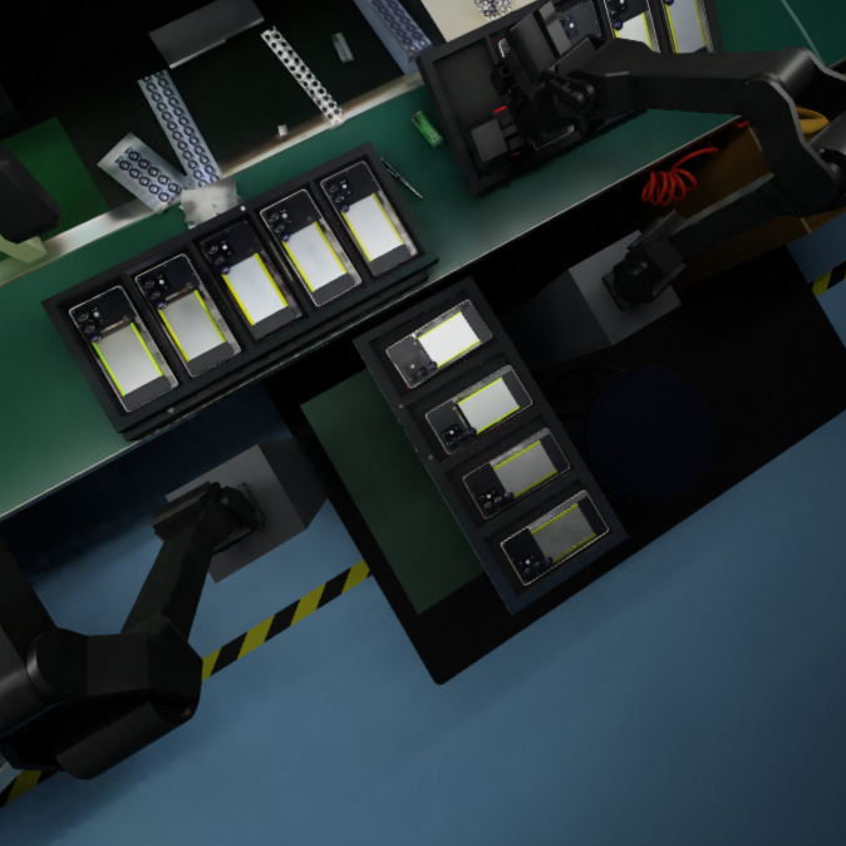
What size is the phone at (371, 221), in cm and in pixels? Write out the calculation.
Physical size ≈ 16.7 cm
Opposite edges: (341, 170), (397, 265)
Size in the image = √((397 - 341)² + (265 - 170)²) = 110 px
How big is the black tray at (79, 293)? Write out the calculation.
Physical size ≈ 51.7 cm
Opposite edges: (80, 369), (402, 194)
Size in the image = √((402 - 80)² + (369 - 194)²) = 366 px
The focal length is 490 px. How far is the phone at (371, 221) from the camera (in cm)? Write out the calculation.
Depth = focal length × physical size / size in the image = 490 × 16.7 / 110 = 74.4 cm
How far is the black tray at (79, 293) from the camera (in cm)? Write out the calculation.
Depth = focal length × physical size / size in the image = 490 × 51.7 / 366 = 69.2 cm
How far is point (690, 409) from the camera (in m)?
1.08
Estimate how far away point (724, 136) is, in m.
1.03
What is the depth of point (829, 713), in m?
1.53
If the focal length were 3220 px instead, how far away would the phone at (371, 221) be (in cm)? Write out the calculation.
Depth = focal length × physical size / size in the image = 3220 × 16.7 / 110 = 488.9 cm
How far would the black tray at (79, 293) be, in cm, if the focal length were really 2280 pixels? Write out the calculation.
Depth = focal length × physical size / size in the image = 2280 × 51.7 / 366 = 322.1 cm
